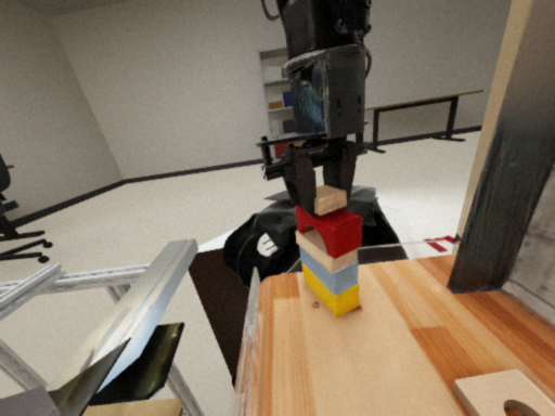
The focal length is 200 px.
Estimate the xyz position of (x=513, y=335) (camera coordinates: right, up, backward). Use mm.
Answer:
(189, -102, -159)

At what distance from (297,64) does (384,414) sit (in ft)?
0.763

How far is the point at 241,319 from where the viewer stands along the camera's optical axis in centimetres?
49.5

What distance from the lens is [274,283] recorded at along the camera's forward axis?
249 mm

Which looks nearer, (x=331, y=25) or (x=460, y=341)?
(x=331, y=25)

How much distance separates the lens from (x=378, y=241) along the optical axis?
1.394 feet

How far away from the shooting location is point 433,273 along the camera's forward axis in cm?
22.6

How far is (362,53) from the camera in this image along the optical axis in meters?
0.115

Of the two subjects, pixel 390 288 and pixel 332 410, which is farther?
pixel 390 288

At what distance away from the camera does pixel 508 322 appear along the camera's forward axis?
16.8 centimetres

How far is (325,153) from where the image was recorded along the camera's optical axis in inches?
6.37

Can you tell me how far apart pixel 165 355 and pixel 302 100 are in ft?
0.814

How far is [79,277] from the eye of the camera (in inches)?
11.90

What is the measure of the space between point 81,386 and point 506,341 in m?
0.310

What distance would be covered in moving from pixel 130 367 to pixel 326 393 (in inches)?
6.74

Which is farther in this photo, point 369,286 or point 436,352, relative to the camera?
point 369,286

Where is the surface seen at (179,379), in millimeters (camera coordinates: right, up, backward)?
(-210, -367, -424)

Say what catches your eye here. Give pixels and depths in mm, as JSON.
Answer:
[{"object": "yellow block", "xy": [349, 299], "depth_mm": 191}, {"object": "plain wooden block", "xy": [330, 197], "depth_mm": 163}, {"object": "blue block", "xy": [340, 281], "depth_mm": 179}]
